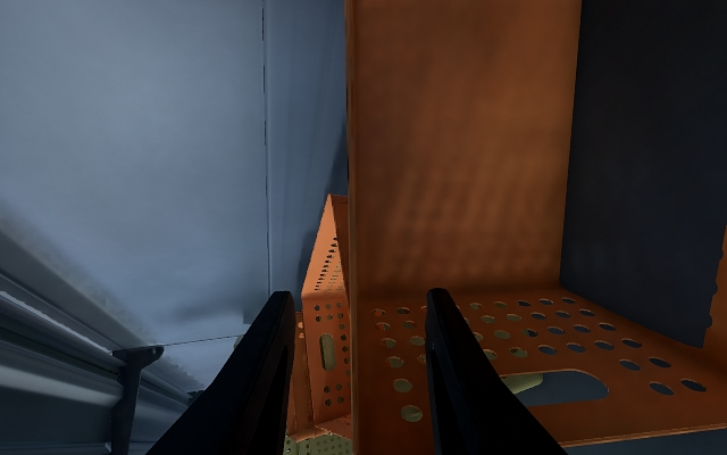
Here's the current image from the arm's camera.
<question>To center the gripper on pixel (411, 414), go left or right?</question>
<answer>right</answer>
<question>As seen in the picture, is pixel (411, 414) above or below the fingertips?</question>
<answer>Below</answer>
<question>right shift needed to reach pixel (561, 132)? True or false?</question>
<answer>True</answer>
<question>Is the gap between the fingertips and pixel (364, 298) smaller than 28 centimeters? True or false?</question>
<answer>True</answer>
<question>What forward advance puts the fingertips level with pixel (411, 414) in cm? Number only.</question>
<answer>1.1</answer>
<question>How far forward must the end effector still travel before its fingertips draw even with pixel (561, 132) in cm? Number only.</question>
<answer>13.8</answer>
